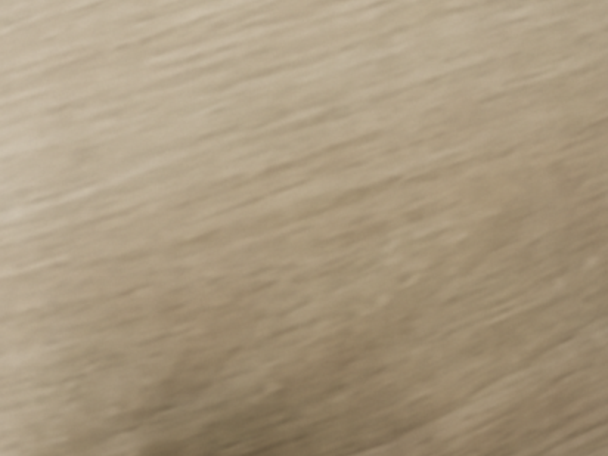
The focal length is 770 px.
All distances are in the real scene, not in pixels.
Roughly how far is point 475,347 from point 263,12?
8.1cm

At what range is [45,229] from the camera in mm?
143

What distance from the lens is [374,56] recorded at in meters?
0.152

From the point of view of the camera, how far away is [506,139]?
0.513ft

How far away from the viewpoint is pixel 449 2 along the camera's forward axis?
0.506 feet

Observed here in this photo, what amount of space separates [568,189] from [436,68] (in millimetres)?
39

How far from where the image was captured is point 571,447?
0.526ft

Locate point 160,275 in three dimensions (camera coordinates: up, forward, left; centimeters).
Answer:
(-0.9, 14.6, 2.8)

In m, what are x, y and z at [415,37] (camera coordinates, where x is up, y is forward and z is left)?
(0.038, 0.153, -0.023)

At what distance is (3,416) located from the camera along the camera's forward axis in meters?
0.142

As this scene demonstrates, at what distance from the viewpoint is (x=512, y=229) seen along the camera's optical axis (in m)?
0.157

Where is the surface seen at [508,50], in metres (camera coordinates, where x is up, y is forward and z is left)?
(0.036, 0.156, -0.044)

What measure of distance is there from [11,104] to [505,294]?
0.353ft

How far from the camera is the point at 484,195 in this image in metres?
0.156

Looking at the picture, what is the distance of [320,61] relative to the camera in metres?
0.150

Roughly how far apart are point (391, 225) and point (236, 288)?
0.033 metres
